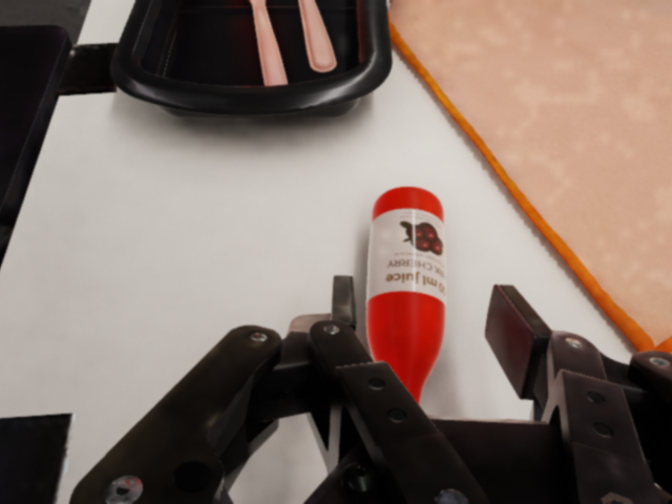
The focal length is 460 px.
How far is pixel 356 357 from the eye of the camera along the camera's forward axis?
10.8cm

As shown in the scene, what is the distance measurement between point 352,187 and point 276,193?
0.131ft

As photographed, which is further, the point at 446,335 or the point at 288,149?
the point at 288,149

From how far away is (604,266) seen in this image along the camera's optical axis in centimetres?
21.6

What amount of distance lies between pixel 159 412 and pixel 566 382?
8.2 centimetres

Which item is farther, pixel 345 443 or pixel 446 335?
pixel 446 335

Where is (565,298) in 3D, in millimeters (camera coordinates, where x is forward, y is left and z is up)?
(211, -105, -21)

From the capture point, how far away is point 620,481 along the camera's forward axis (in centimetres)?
7.3

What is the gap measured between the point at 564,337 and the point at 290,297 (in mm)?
120

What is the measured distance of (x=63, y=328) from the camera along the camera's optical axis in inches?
7.95

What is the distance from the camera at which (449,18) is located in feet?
1.036

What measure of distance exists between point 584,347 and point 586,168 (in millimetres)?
164

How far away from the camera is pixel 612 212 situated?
0.764 feet

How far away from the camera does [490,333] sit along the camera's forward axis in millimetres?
161

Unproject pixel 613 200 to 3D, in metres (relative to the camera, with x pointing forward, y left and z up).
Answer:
(0.237, -0.143, 0.027)

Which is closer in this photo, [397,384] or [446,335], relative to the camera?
[397,384]

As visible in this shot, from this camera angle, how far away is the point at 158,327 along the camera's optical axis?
0.202 metres
